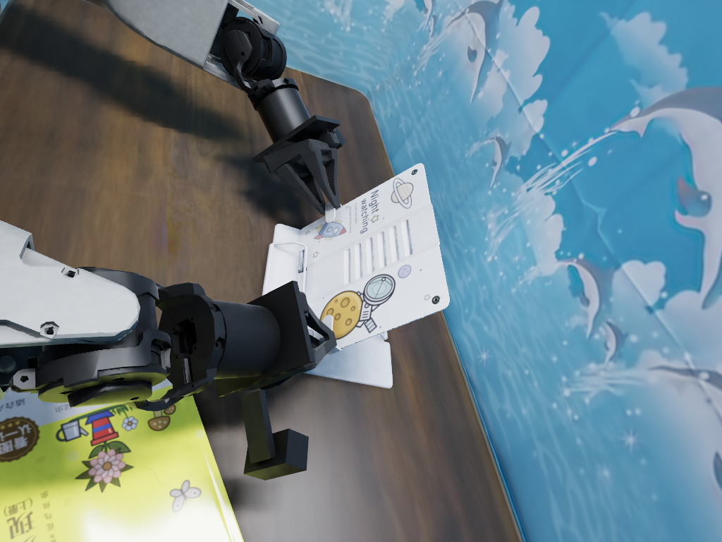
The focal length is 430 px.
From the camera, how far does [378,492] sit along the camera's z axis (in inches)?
17.01

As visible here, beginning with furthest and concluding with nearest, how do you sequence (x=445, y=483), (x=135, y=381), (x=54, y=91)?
(x=54, y=91) → (x=445, y=483) → (x=135, y=381)

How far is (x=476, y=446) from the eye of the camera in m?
0.517

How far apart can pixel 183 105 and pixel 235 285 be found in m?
0.327

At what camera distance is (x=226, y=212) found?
56.2 cm

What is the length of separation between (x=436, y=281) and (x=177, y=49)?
1.333ft

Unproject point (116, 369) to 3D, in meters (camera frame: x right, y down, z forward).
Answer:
(-0.124, 0.050, 0.220)

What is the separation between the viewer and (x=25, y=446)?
0.327 metres

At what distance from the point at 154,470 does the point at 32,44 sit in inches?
23.43

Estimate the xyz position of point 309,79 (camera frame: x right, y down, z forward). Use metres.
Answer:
(-0.103, -0.384, 0.867)

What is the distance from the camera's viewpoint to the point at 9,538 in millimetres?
295

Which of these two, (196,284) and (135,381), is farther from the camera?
(196,284)

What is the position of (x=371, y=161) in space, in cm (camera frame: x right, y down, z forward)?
(2.0, -19.9, 78.7)

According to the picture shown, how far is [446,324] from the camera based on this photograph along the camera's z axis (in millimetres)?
619

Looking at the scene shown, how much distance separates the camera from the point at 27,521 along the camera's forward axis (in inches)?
11.95

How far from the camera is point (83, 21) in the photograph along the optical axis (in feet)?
2.176

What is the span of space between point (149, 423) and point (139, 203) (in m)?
0.265

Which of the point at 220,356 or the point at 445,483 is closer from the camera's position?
the point at 220,356

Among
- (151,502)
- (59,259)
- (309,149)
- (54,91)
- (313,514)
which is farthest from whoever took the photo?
(54,91)

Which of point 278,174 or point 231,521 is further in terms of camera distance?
point 278,174

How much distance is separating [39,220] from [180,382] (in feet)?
0.946

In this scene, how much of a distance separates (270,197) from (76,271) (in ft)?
1.348

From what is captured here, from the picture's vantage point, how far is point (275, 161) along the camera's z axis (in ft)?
1.751
